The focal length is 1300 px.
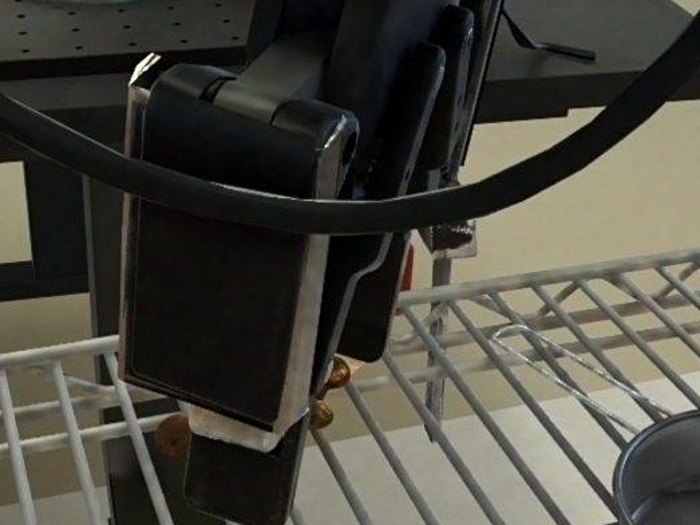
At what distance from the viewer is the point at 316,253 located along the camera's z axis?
205mm

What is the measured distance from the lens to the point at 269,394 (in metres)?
0.216

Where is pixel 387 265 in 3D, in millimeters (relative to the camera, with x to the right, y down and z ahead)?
(9, 1, 314)

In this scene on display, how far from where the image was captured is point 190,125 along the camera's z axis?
0.195 m

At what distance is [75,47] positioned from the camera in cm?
65.1

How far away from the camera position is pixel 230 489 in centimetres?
26.3

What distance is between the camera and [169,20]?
686 millimetres

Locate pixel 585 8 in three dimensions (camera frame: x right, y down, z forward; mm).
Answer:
(136, -147, 754)

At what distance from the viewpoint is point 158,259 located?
0.690 ft

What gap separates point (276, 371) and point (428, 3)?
80 millimetres

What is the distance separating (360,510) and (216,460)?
16.3 cm

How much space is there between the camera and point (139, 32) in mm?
670

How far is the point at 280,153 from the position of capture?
0.630 feet

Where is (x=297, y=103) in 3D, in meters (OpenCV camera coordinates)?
(-0.008, -0.024, 0.198)
